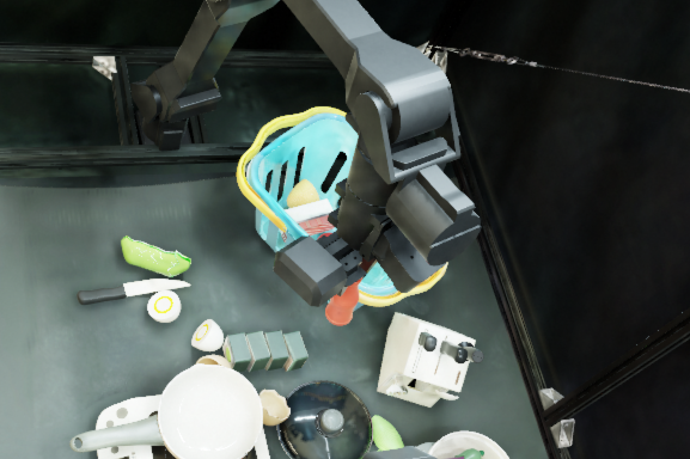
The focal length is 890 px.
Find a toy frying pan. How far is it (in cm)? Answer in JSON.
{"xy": [209, 430], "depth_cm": 99.5}
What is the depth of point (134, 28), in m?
1.290
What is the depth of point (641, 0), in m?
0.964
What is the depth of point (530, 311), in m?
1.216
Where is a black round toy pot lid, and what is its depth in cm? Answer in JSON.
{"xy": [340, 418], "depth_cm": 105.4}
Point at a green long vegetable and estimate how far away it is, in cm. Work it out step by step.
Location: (145, 256)
Endpoints: (122, 248), (186, 270)
Apparent size = √((186 - 122)² + (270 - 248)²) = 68 px
True size ≈ 8.2 cm
Depth = focal length × true size / apparent size = 890 × 8.2 / 68 = 107.3 cm
